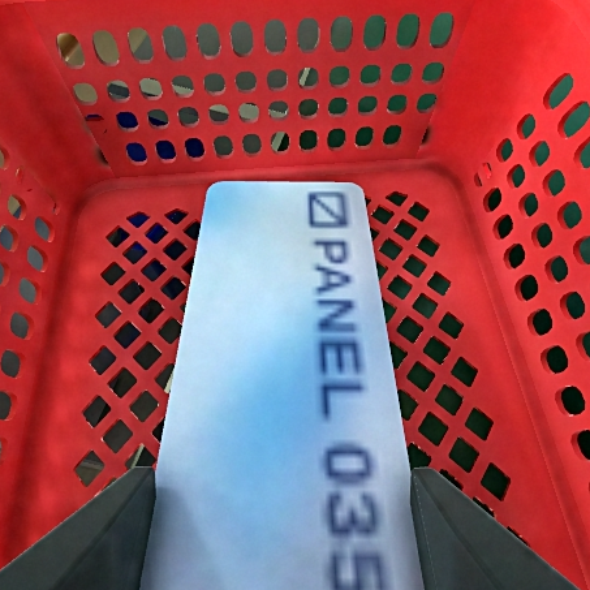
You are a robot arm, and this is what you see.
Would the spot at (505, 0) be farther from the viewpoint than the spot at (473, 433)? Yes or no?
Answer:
no
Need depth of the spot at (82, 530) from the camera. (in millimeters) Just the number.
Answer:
56
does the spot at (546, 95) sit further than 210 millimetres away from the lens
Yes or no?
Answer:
no
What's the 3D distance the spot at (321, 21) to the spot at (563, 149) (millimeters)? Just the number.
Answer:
63
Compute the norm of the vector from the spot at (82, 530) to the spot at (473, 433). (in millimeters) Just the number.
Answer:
91
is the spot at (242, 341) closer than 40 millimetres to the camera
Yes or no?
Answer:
no
